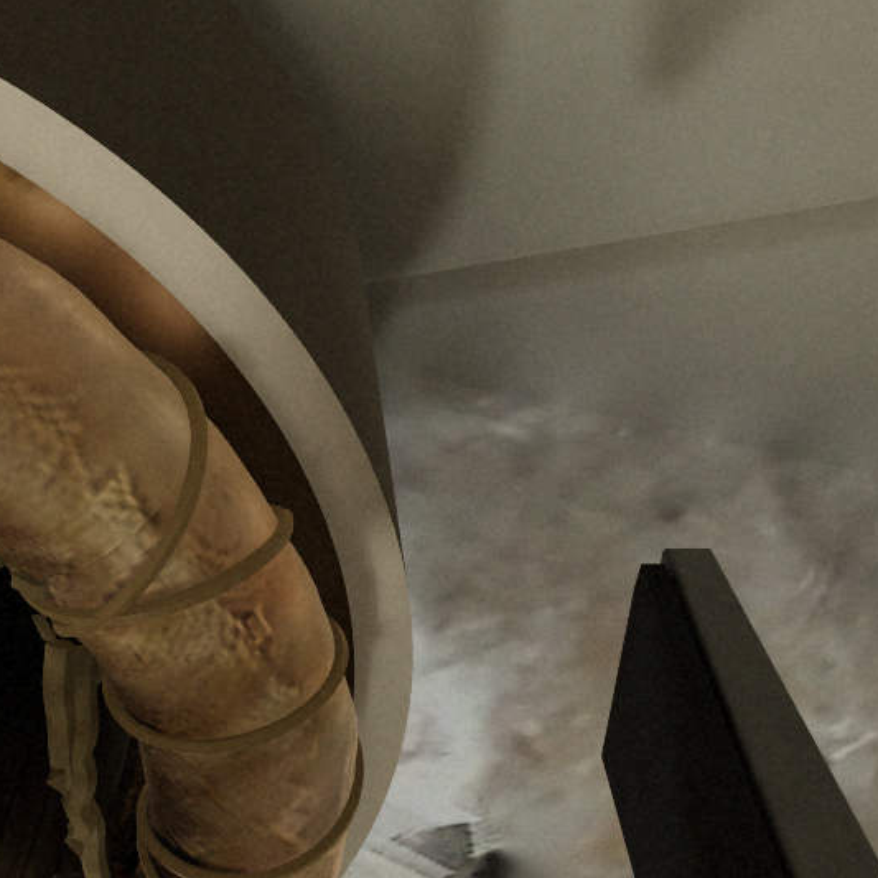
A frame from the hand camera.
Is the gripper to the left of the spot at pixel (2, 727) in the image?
no
